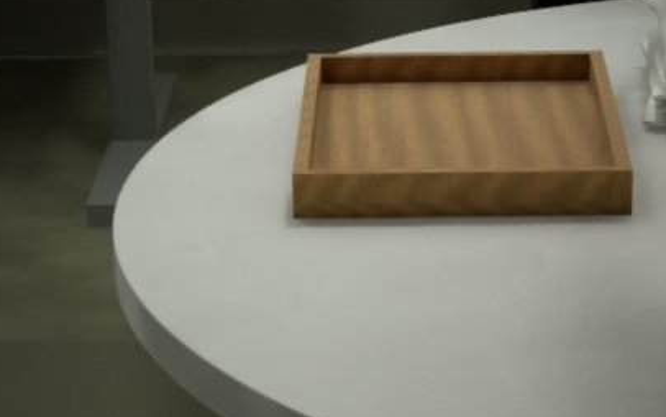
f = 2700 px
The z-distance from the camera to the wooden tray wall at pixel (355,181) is 1.43 metres.
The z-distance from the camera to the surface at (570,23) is 1.81 metres.
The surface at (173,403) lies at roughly 3.12 metres from the camera.
